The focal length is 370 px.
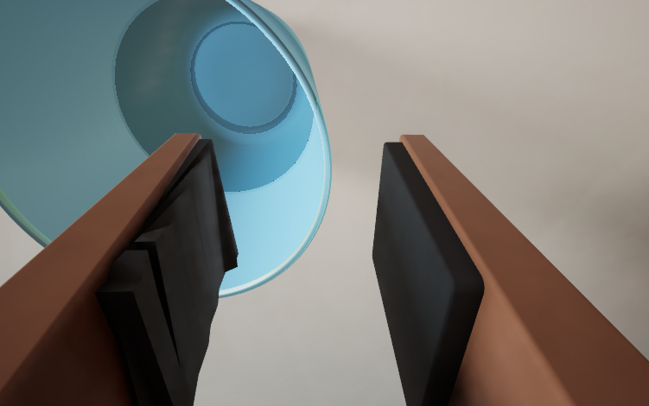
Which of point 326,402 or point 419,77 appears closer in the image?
point 419,77

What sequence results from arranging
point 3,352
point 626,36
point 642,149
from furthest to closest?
point 642,149 > point 626,36 > point 3,352

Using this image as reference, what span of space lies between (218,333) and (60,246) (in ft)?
0.69

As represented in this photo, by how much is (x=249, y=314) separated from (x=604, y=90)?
203 mm

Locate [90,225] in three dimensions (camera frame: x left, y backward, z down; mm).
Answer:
(24, -38, 2)

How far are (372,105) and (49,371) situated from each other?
0.14m

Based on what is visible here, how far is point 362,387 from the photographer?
9.78 inches

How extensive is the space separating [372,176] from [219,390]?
19.5 cm

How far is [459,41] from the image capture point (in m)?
0.14

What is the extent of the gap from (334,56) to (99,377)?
5.25 inches

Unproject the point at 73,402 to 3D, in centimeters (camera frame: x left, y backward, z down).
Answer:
(2.0, -2.9, 1.6)

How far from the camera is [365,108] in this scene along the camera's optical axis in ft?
0.50

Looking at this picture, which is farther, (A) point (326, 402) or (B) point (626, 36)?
(A) point (326, 402)

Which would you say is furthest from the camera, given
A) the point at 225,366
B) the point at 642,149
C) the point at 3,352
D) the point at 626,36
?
the point at 225,366

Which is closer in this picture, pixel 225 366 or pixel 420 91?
pixel 420 91

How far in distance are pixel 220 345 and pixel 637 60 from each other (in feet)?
0.83

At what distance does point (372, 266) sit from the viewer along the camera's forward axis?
0.19m

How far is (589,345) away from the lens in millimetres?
26

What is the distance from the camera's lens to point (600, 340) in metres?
0.03

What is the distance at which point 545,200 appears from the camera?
0.17m

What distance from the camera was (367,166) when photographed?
0.17 m

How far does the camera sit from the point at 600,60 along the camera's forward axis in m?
0.14

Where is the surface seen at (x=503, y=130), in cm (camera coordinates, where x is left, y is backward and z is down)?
(-7.5, -15.3, -3.0)
